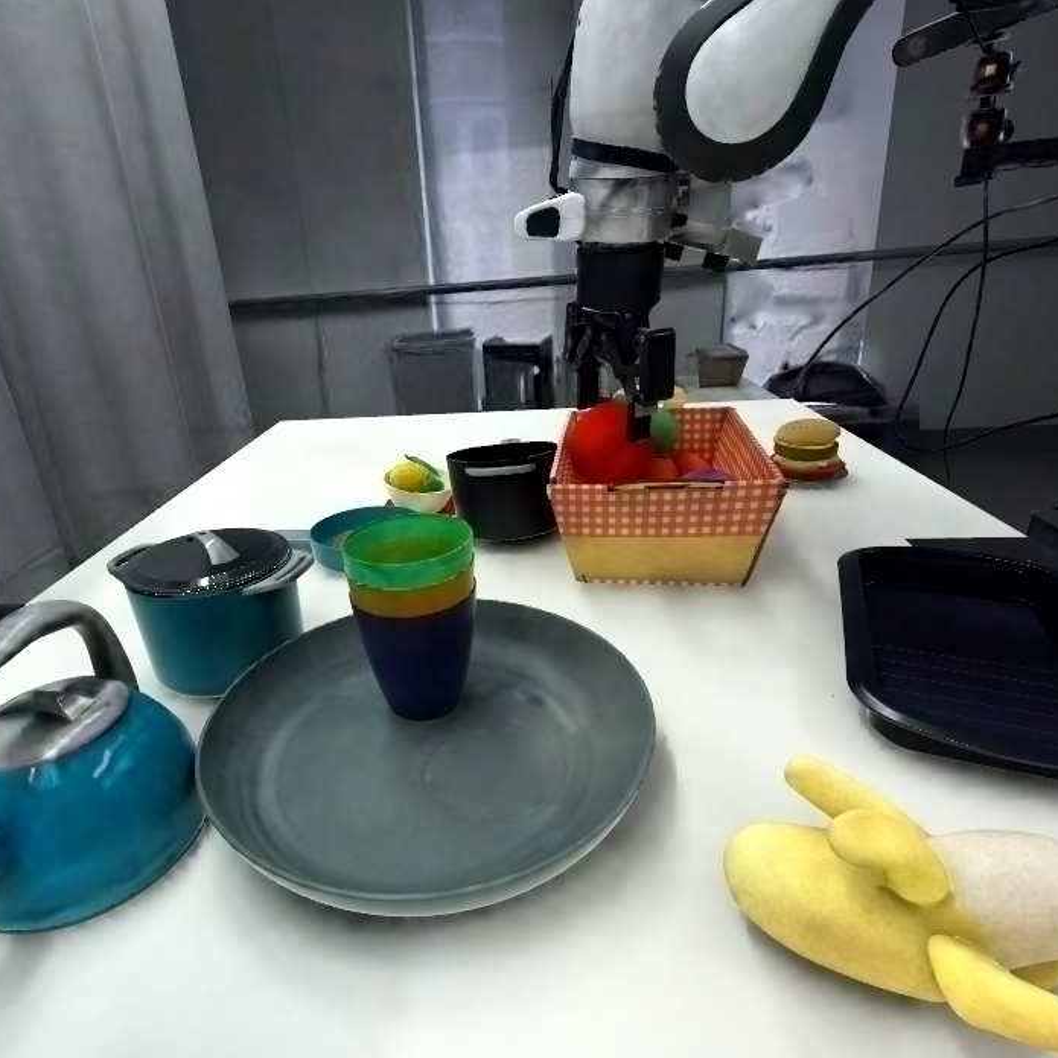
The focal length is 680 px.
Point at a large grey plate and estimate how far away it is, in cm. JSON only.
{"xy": [443, 815], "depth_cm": 35.4}
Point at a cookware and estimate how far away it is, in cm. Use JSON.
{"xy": [191, 571], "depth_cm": 44.5}
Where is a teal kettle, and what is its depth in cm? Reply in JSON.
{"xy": [82, 806], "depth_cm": 30.9}
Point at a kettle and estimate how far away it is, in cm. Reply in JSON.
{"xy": [43, 732], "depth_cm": 31.9}
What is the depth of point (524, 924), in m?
0.30
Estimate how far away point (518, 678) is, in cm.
46.1
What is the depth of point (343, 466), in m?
0.97
